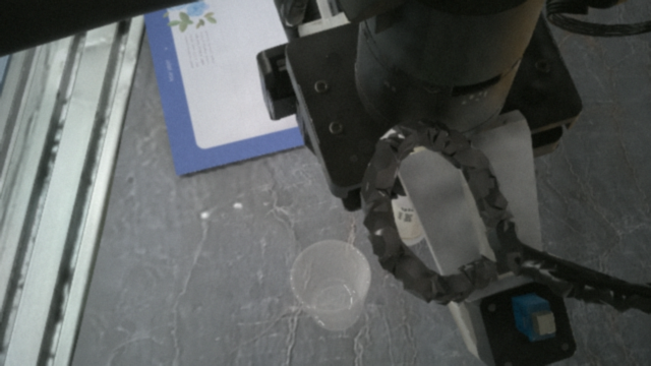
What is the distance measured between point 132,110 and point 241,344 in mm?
186

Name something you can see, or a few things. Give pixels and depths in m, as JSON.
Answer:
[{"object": "small clear cup", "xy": [324, 278], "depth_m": 0.663}]

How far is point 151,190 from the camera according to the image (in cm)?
71.7

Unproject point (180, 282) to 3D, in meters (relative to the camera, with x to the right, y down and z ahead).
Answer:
(-0.089, 0.061, 0.684)

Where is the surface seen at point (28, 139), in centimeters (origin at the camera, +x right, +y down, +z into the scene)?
(-19.6, -2.9, 74.2)

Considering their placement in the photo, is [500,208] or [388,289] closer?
[500,208]

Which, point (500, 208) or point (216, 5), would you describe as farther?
point (216, 5)

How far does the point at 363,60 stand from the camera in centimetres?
39.7

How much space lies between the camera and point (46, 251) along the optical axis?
2.295ft

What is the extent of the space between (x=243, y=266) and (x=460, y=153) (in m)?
0.317

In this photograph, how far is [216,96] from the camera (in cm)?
74.4

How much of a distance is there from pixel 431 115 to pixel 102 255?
1.175 ft

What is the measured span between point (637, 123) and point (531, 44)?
0.299 m

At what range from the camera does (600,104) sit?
0.721 metres

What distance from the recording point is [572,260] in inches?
26.35

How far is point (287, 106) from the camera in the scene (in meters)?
0.595

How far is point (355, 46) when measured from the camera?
43.7 centimetres

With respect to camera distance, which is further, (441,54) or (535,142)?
(535,142)
